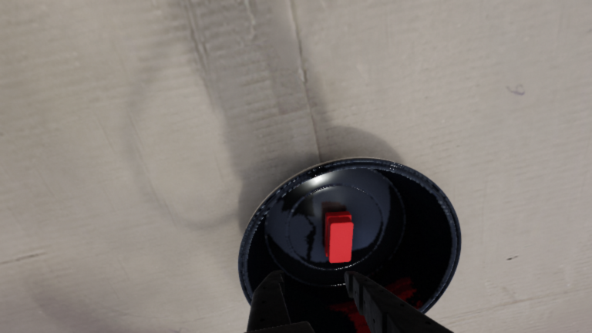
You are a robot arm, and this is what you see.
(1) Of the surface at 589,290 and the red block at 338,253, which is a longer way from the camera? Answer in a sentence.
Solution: Of the surface at 589,290 and the red block at 338,253, the camera is farther from the surface at 589,290.
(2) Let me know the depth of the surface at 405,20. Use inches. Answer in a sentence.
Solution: The estimated depth of the surface at 405,20 from the camera is 5.0 inches.
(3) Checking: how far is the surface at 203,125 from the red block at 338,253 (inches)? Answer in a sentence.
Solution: Measured in 3D, the distance from the surface at 203,125 to the red block at 338,253 is 5.4 inches.
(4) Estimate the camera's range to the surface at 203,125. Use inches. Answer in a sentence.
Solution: The surface at 203,125 sits 5.4 inches from the camera.
